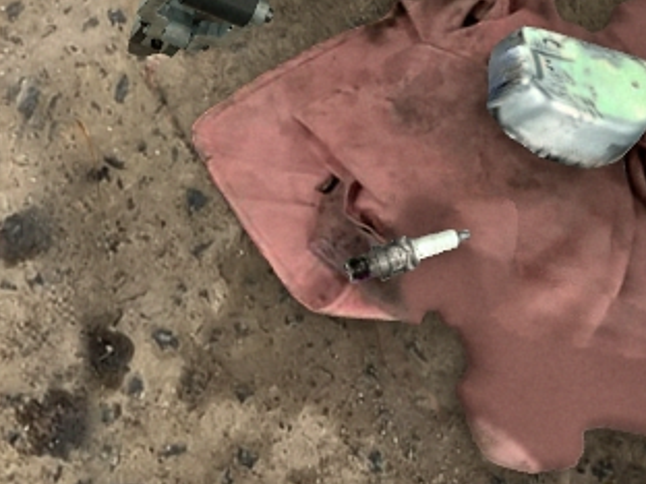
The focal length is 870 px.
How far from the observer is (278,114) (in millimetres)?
500

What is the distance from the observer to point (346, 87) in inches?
20.04

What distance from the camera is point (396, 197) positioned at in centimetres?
50.3

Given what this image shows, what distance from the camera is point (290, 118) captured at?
50.2 cm

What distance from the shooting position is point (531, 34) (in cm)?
50.4

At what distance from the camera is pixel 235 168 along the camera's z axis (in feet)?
1.614

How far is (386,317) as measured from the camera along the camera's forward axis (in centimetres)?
50.4

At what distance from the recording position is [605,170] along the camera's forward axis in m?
0.518

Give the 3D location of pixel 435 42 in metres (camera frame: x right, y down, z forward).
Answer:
(0.065, -0.118, 0.518)
